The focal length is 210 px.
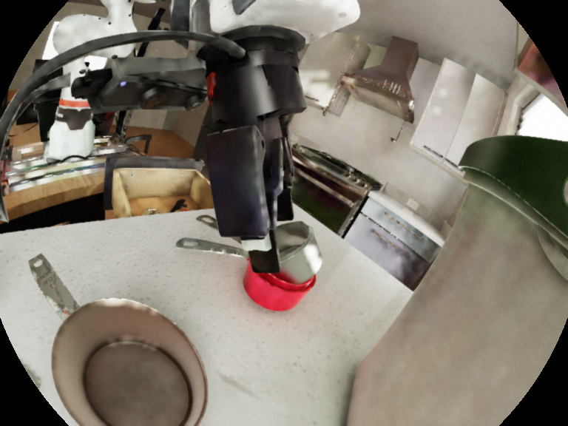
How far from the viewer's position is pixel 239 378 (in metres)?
0.118

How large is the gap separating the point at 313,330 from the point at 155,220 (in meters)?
0.227

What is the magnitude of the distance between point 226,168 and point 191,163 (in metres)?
0.563

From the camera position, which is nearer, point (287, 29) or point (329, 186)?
point (287, 29)

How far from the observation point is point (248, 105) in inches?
4.65

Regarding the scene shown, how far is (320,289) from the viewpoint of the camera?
0.252 meters

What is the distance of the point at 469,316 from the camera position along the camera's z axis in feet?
0.199

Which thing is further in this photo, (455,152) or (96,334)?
(455,152)

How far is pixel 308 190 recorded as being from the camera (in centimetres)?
161.7

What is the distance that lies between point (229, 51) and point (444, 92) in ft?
6.490

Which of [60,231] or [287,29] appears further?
[60,231]

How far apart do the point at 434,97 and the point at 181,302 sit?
2.018 meters

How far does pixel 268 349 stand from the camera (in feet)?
0.495

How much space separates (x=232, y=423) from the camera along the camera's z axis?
8.3 centimetres

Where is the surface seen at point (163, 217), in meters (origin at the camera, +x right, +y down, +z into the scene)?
(-0.159, 0.005, 0.243)

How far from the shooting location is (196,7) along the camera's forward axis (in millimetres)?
90

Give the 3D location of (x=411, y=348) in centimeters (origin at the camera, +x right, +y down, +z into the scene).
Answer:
(7.8, 8.3, 9.2)
